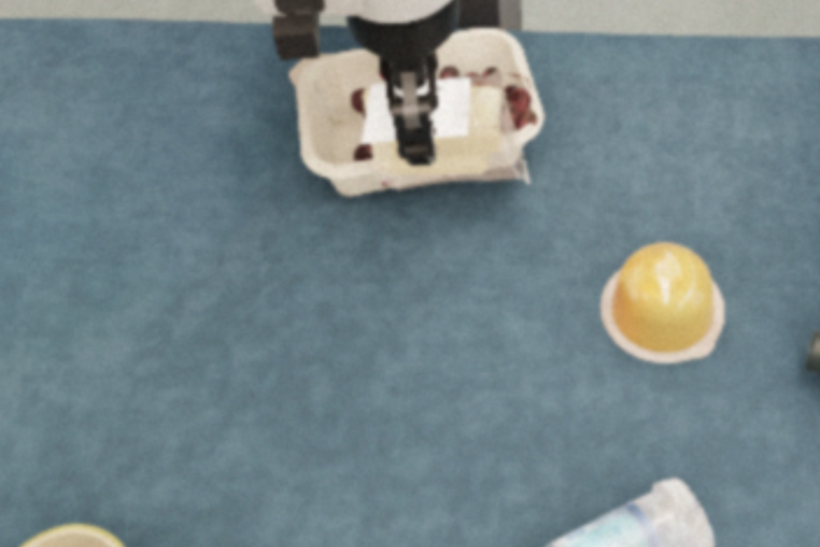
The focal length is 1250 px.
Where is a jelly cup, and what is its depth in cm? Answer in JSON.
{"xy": [639, 296], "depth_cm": 88.7}
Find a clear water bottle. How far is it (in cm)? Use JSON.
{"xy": [648, 541], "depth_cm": 77.8}
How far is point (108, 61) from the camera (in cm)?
108.9
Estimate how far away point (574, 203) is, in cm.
99.4
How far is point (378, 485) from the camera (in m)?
0.86
